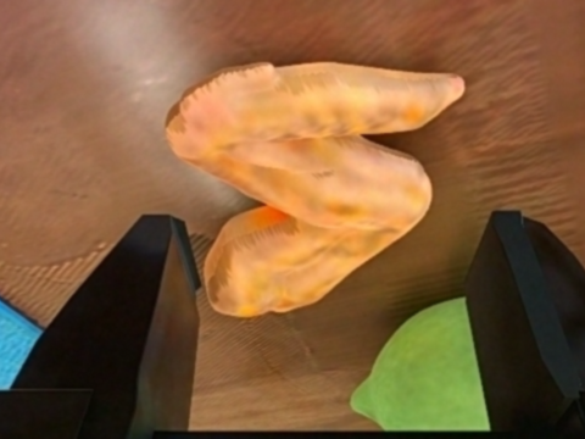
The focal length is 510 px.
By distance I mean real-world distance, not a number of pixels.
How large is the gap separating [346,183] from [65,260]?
8.3 cm

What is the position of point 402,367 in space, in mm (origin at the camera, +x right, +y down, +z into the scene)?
(27, 36, 121)

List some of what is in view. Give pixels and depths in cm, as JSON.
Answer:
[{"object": "chicken wing", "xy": [321, 173], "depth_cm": 9.0}]

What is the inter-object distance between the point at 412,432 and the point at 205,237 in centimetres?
7.5

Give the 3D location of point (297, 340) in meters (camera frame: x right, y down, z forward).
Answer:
(0.002, 0.038, 0.158)

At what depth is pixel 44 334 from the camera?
70mm

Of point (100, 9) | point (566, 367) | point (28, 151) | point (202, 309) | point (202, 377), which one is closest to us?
point (566, 367)

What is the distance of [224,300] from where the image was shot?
0.365 ft

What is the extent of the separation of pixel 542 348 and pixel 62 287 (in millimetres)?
123

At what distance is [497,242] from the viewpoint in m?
0.080

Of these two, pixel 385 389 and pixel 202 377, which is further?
pixel 202 377

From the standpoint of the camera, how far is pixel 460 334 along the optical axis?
0.117 metres

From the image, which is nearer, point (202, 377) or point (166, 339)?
point (166, 339)

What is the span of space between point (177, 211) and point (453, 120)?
66 millimetres

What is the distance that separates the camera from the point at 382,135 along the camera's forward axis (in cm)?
10.3

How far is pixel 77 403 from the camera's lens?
0.204ft

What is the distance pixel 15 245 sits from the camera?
13.1 cm

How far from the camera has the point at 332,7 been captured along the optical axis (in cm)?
8.6
